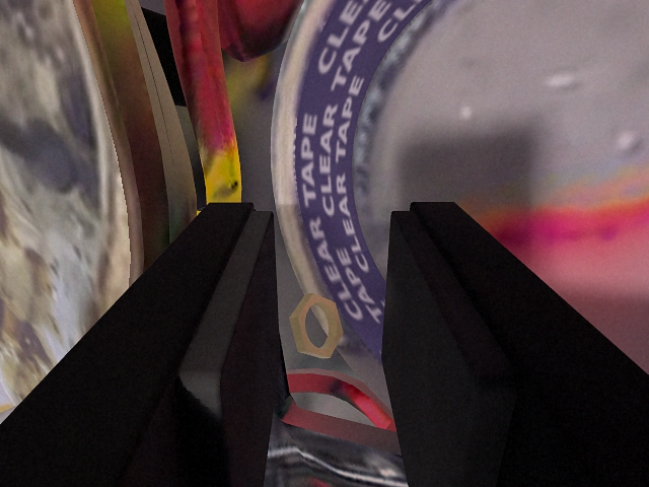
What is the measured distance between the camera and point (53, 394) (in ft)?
0.083

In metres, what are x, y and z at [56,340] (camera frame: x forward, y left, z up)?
(0.111, 0.070, -0.025)

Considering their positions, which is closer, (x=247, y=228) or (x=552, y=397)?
(x=552, y=397)

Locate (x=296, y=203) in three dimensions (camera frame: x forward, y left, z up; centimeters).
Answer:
(8.5, 0.6, 0.8)

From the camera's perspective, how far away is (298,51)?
80 millimetres

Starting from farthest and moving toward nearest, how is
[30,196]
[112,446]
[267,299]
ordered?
1. [30,196]
2. [267,299]
3. [112,446]

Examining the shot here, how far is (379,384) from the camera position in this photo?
0.078 metres

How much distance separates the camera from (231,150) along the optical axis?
81mm

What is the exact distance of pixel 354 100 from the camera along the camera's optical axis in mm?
98

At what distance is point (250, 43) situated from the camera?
92mm

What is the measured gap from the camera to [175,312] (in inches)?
1.33

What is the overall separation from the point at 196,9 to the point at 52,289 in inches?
2.75

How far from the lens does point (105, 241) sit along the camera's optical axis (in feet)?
0.242

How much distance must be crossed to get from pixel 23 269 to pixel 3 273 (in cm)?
1.6

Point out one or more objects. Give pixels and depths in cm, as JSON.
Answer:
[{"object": "small brass nut", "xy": [299, 340], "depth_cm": 7.4}]

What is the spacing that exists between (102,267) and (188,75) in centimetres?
3.9

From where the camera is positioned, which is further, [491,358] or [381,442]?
[381,442]
